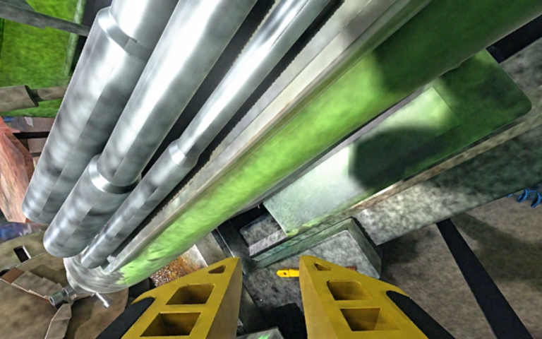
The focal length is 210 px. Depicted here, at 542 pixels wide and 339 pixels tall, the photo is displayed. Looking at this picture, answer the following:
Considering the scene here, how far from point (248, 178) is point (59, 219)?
0.351 feet

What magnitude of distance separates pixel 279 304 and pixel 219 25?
453 mm

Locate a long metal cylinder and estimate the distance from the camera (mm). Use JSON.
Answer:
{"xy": [241, 73], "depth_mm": 61}

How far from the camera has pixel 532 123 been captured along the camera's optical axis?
23.5 cm

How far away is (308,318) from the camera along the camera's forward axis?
0.257 feet

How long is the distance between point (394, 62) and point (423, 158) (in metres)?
0.19

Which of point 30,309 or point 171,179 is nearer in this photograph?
point 171,179

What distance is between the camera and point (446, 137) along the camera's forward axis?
0.691 feet

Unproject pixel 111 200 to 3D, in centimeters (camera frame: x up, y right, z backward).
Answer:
(-1.5, -7.6, -10.1)

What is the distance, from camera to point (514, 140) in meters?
0.25

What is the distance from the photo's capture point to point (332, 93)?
77mm

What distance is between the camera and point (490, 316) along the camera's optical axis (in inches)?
14.90

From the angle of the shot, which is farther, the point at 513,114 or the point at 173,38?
the point at 513,114

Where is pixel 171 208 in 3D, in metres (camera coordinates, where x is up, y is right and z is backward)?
(-0.019, -0.048, -0.103)

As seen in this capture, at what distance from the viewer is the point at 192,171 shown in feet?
0.32

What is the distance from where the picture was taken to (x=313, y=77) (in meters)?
0.06

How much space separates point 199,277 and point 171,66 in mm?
69

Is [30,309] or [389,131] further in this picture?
[30,309]
